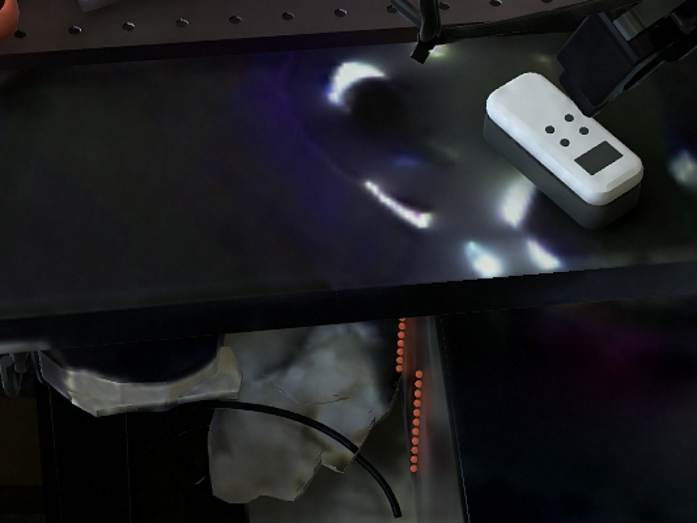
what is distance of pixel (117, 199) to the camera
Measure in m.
Approx. 1.06 metres.

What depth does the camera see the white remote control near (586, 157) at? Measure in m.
Approx. 1.05 metres.

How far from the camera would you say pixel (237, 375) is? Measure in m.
Approx. 1.07 metres.

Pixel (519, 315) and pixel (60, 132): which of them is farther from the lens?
Pixel (519, 315).

